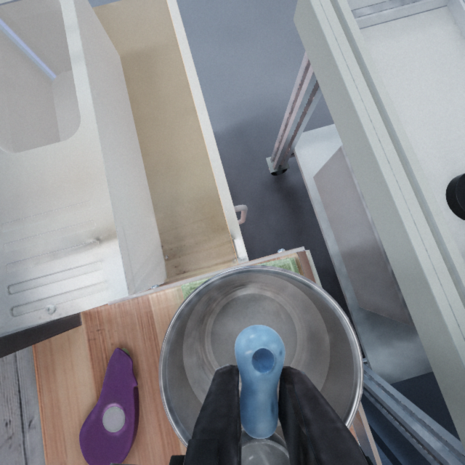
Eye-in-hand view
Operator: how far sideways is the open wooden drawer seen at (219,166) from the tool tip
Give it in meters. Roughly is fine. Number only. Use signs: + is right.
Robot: -0.03
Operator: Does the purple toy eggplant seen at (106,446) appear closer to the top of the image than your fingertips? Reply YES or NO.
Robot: NO
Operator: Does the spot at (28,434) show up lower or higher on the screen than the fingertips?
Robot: lower
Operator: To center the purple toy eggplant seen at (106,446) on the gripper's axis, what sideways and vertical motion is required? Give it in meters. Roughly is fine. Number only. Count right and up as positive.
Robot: -0.11, -0.09
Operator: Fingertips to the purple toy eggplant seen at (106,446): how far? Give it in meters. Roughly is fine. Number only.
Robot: 0.15
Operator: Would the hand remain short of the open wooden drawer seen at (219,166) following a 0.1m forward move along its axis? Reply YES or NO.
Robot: YES
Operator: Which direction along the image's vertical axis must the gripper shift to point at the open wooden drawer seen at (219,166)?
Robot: up
